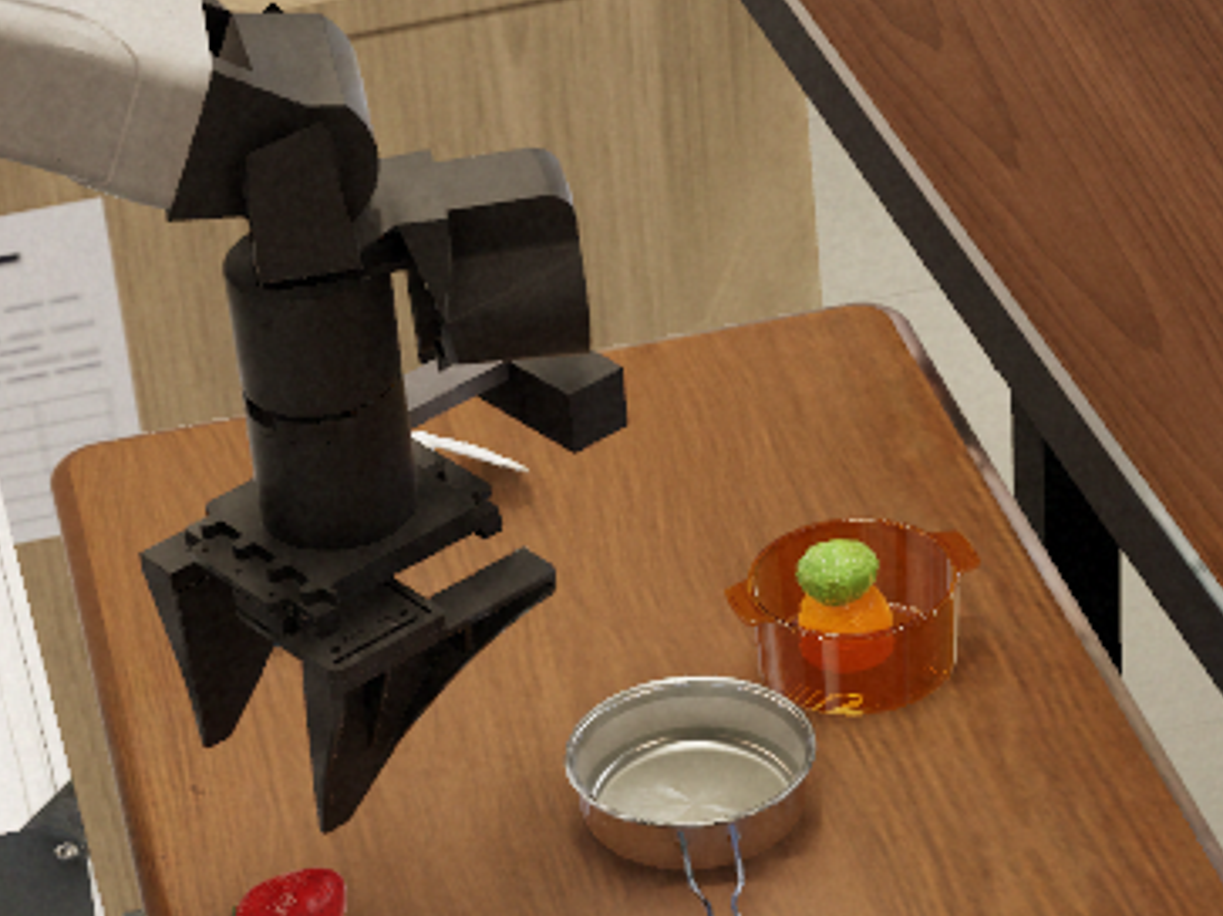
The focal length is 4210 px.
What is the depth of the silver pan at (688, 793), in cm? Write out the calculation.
Actual span: about 9.5 cm
Edges: (572, 728), (786, 834)
Span in pixels = sqrt((786 - 572)^2 + (834 - 728)^2) = 239 px
Distance from the camera = focal length * actual span / span in pixels = 4210 * 9.5 / 239 = 167.3 cm
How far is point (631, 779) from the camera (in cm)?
165.3
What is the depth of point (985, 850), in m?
1.590
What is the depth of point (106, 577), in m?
1.820
